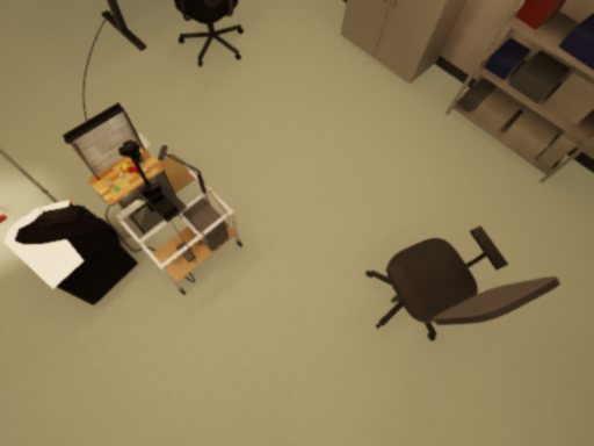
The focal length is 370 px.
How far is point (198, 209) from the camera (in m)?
2.34
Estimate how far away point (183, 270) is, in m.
2.48
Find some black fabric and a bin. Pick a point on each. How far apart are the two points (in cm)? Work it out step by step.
Black fabric: at (52, 220), depth ≈ 219.2 cm
Bin: at (103, 265), depth ≈ 231.8 cm
Offset in the image plane ≈ 37.0 cm
Depth offset = 231.8 - 219.2 = 12.6 cm
Straight-line distance = sqrt(offset in the image plane^2 + depth offset^2) = sqrt(37.0^2 + 12.6^2) = 39.1 cm
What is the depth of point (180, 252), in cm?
213.0
